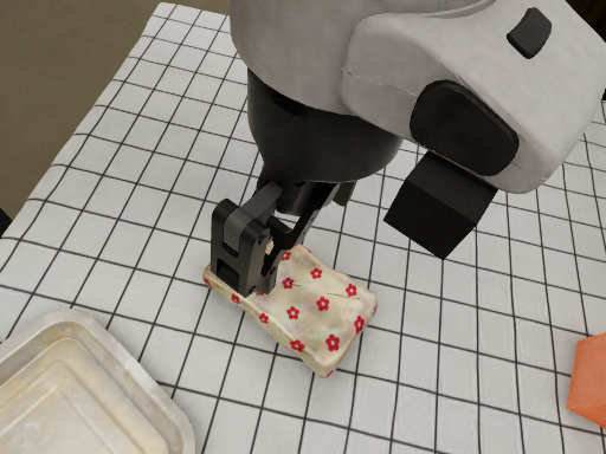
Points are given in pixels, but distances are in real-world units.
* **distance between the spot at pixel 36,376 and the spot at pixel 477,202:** 37 cm
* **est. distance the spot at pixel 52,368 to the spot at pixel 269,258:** 25 cm
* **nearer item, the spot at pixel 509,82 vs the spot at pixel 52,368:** The spot at pixel 509,82
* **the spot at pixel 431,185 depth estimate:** 13 cm
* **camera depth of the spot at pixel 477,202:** 13 cm
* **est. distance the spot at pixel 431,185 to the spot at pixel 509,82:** 3 cm
